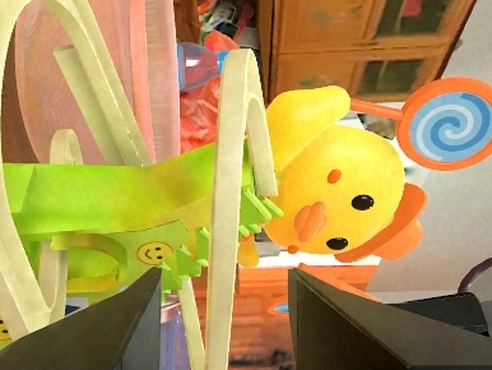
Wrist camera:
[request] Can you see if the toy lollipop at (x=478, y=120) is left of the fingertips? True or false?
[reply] False.
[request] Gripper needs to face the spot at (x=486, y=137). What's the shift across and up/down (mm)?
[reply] It needs 110 mm right and 50 mm up.
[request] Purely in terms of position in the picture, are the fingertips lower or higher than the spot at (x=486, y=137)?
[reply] The fingertips are lower in the picture.
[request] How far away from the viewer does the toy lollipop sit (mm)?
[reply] The camera is 238 mm from the toy lollipop.
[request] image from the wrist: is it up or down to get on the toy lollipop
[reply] Camera frame says up.
